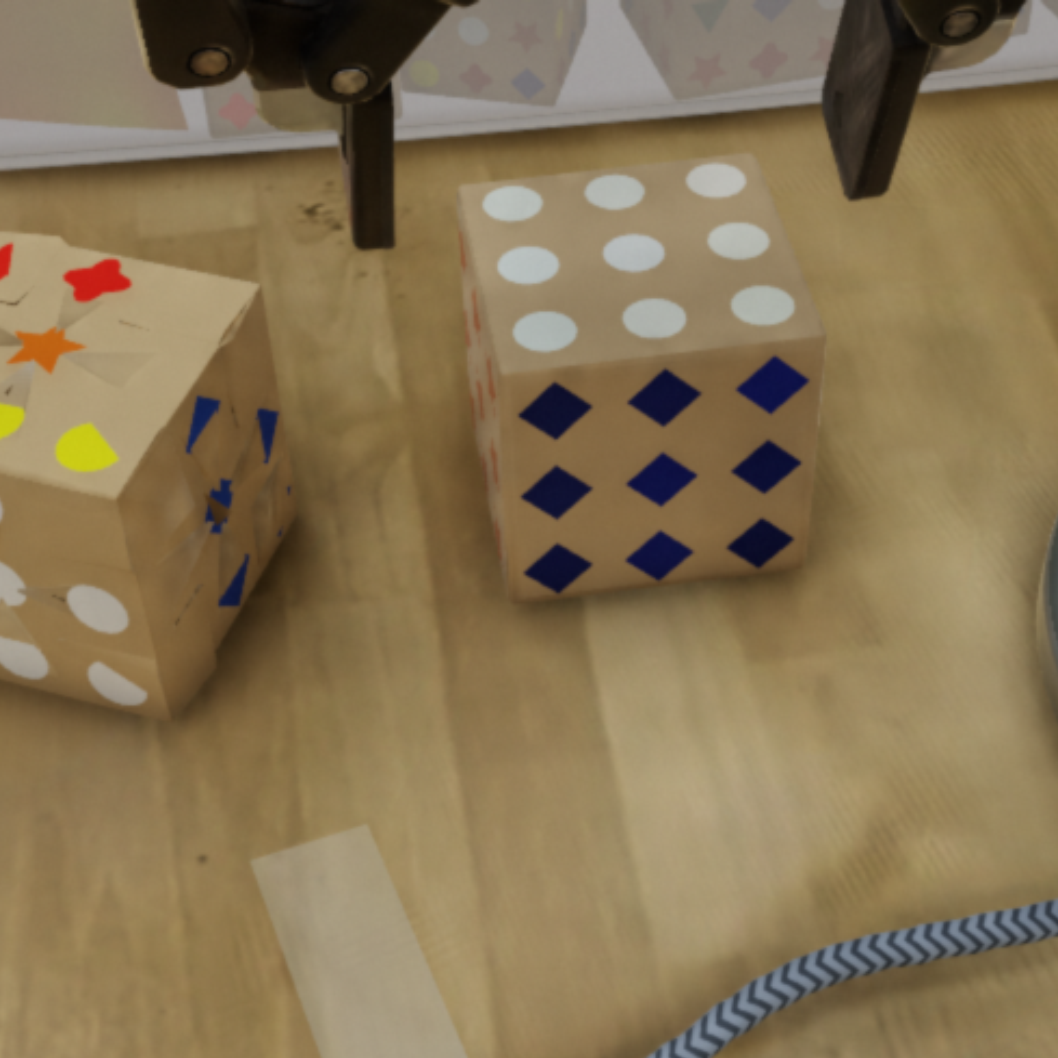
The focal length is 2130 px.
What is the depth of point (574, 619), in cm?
38.6
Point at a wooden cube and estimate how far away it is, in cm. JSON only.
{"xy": [135, 513], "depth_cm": 33.8}
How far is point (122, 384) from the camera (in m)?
0.348
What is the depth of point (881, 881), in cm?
34.3
